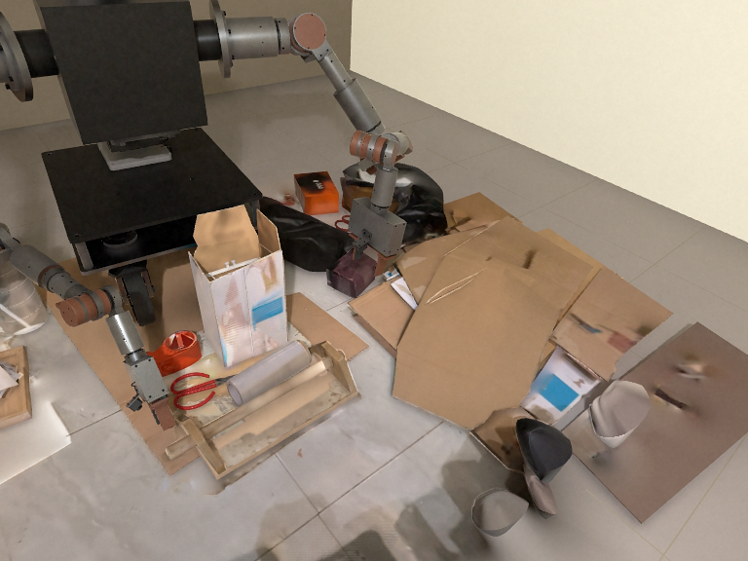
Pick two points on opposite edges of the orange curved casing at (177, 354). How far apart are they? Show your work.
Physical size ≈ 9.6 cm
Opposite edges: (167, 338), (186, 367)
Size in the image = sqrt((186 - 167)^2 + (367 - 338)^2) = 35 px
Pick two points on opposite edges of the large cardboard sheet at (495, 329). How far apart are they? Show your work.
Physical size ≈ 37.5 cm
Opposite edges: (424, 293), (543, 353)
Size in the image = sqrt((543 - 424)^2 + (353 - 293)^2) = 133 px
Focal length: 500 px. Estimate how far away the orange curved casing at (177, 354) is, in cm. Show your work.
Depth = focal length * physical size / size in the image = 500 * 9.6 / 35 = 137.1 cm
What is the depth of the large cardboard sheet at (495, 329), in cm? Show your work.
Depth = focal length * physical size / size in the image = 500 * 37.5 / 133 = 141.0 cm
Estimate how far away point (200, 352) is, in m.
1.339
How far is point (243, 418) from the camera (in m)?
1.210
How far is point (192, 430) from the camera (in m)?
1.096
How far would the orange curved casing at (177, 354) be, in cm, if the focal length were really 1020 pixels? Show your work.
Depth = focal length * physical size / size in the image = 1020 * 9.6 / 35 = 279.8 cm
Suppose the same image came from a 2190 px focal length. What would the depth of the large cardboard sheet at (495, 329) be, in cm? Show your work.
Depth = focal length * physical size / size in the image = 2190 * 37.5 / 133 = 617.5 cm
